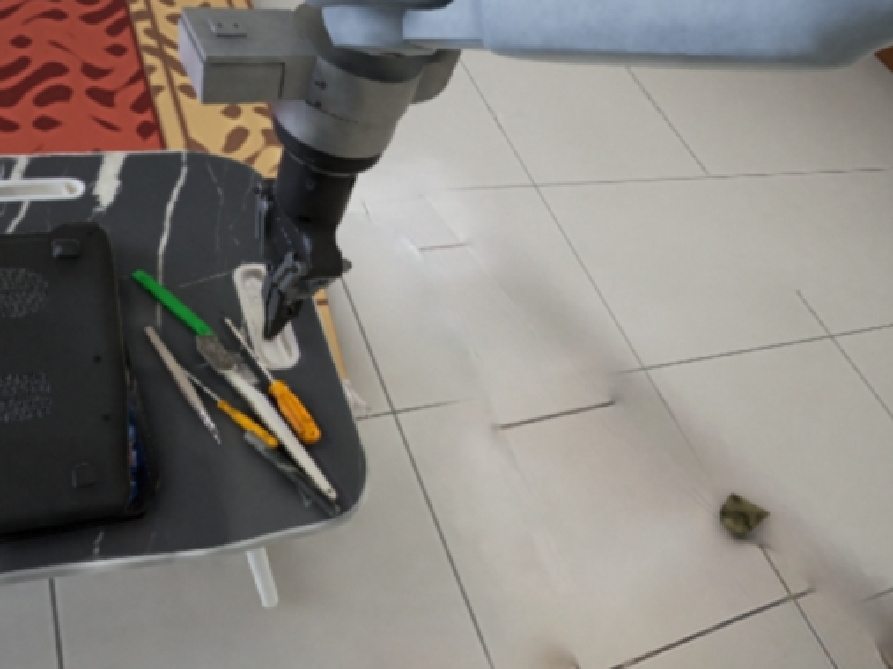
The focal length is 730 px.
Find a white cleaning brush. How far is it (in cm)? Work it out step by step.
Pixel: (214, 354)
Endpoints: (200, 334), (336, 497)
Size in pixels = sqrt((336 - 200)^2 + (497 - 334)^2) = 212 px
Real size ≈ 16.7 cm
Depth = focal length * real size / size in pixels = 730 * 16.7 / 212 = 57.5 cm
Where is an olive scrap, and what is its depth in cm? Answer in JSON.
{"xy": [742, 520], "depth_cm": 94.9}
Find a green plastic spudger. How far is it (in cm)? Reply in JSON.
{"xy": [152, 284], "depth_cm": 59.2}
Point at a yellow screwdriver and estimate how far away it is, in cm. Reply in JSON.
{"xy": [302, 419], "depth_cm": 54.5}
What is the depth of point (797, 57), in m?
0.267
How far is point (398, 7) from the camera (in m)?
0.349
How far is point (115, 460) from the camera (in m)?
0.481
